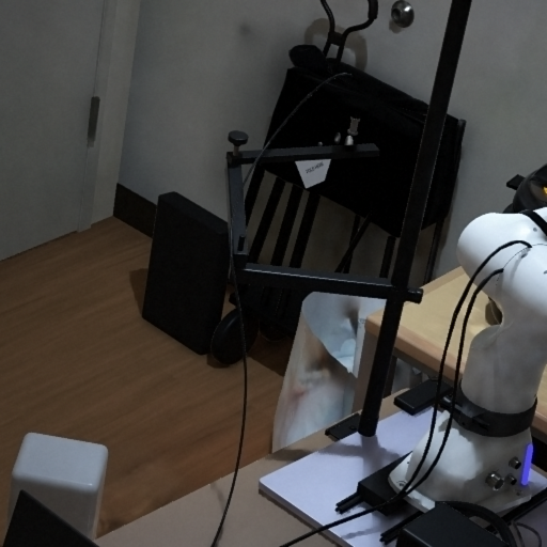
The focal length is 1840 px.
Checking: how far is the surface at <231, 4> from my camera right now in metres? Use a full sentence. The distance from the camera to the surface at <231, 4> is 4.48 metres.
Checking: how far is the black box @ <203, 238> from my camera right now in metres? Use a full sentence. The distance from the camera to the black box @ <203, 238> is 4.33 metres.
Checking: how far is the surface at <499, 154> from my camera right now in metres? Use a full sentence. The distance from the camera to the surface at <499, 154> is 4.10 metres.
